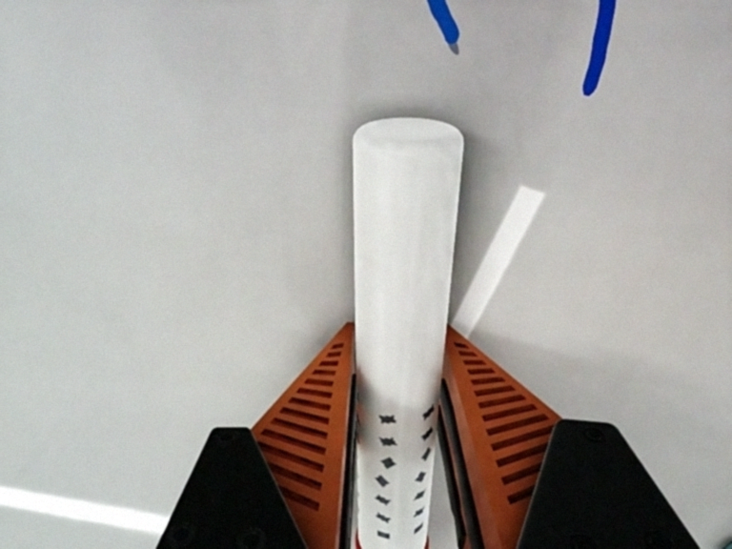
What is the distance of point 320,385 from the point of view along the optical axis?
0.095m

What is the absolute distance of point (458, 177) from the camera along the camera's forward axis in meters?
0.083

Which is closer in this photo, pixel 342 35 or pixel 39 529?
pixel 342 35

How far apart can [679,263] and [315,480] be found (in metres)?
0.087

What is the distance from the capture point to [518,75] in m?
0.089

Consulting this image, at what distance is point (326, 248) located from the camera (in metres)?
0.107

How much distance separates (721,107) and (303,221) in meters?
0.079

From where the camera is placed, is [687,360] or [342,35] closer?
[342,35]

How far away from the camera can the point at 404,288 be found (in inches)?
3.41

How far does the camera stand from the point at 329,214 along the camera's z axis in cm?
10.3

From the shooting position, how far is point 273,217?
0.338ft

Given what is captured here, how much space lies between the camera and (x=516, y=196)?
10.1cm

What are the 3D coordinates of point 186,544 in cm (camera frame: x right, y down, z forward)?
(-2.1, 3.2, 6.1)

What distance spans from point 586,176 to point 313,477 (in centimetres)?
7.3

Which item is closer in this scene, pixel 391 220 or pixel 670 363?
pixel 391 220

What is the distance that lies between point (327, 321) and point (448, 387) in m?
0.030

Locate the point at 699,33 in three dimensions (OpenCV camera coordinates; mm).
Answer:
(55, -40, 86)
